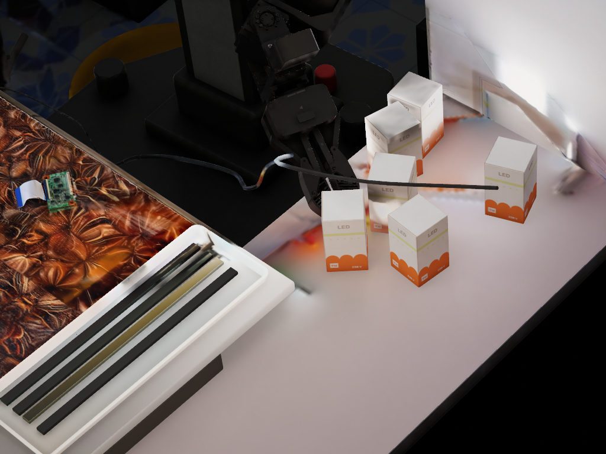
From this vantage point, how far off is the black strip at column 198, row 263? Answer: 6.7 ft
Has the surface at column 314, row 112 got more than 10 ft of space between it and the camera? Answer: No
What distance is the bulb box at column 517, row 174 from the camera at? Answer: 6.7 ft
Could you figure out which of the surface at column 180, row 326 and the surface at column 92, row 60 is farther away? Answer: The surface at column 92, row 60
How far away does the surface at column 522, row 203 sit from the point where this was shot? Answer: 6.8 ft
